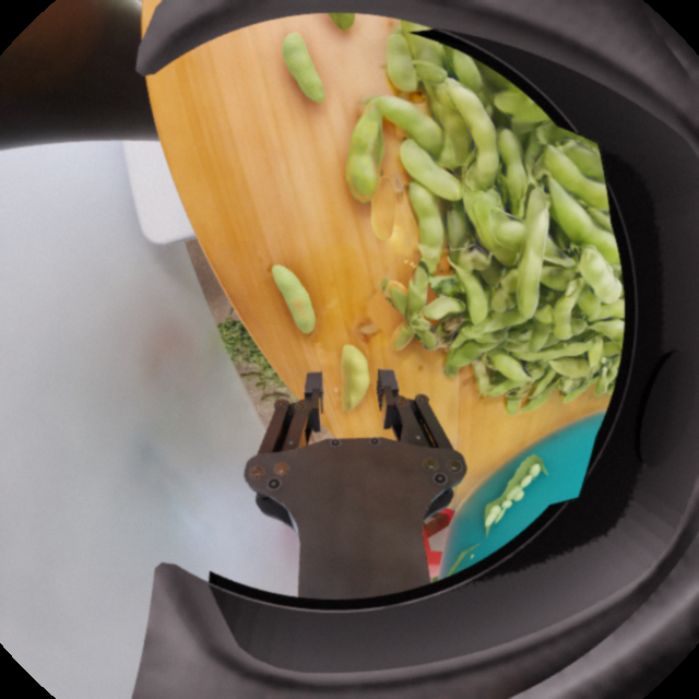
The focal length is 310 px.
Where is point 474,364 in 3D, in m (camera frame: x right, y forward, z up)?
(0.080, 0.190, -0.009)

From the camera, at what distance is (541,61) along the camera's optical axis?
0.030 ft

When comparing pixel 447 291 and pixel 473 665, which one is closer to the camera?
pixel 473 665

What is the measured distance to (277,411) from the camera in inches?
5.82

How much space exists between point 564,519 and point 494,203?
0.143 m

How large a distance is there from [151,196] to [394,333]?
0.678 metres

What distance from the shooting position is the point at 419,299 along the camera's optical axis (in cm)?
15.5

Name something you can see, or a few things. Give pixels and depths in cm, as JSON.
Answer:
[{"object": "green edamame pod", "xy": [357, 381], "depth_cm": 19.8}]

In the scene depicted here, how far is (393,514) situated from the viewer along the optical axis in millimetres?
100

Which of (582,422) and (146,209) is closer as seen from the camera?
(582,422)

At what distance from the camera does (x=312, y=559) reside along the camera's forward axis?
8.6 centimetres

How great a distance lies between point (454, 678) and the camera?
0.042 feet

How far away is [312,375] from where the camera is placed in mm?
171

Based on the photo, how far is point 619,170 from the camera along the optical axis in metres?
0.010

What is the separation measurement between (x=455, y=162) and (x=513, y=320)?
0.084 meters

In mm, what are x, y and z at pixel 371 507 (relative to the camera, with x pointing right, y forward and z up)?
(8, 103, -57)

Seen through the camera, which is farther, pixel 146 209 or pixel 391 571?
pixel 146 209

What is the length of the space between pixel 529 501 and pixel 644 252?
24.9 centimetres
